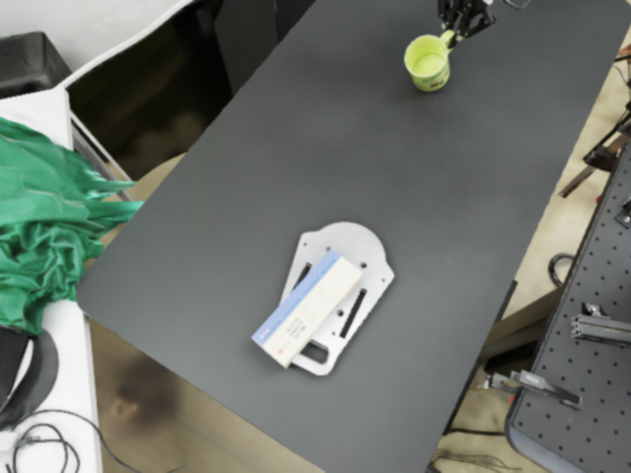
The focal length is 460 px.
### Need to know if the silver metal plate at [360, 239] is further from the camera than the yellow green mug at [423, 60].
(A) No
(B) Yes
(A) No

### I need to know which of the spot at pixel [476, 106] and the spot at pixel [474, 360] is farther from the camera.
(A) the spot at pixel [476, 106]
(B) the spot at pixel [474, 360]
(A) the spot at pixel [476, 106]

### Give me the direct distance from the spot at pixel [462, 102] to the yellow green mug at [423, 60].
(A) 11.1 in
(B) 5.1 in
(B) 5.1 in

